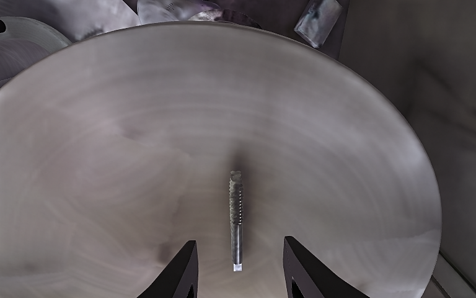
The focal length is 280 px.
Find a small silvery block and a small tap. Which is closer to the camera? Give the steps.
Small silvery block: at (311, 22), depth ≈ 64.2 cm
Small tap: at (234, 204), depth ≈ 11.2 cm
Comparison: 11.2 < 64.2
Closer to the camera: small tap
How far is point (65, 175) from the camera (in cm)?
11.1
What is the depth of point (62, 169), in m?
0.110
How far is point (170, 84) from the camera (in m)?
0.098
